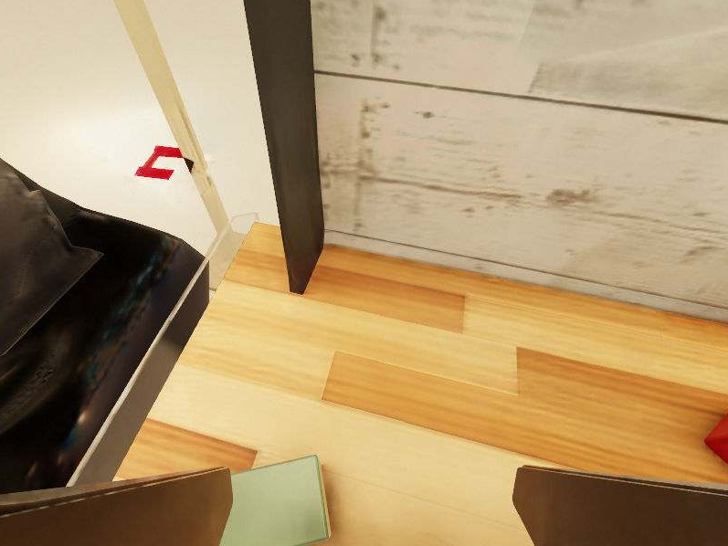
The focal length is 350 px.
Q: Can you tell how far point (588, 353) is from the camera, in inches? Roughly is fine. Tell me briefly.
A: It's 8 in away.
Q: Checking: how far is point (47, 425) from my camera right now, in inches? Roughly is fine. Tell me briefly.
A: It's 10 in away.
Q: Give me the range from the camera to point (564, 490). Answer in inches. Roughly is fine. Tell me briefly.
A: About 3 in from the camera.
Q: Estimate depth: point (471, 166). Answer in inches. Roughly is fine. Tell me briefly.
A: Looks like 7 in.
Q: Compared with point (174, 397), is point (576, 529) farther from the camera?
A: No.
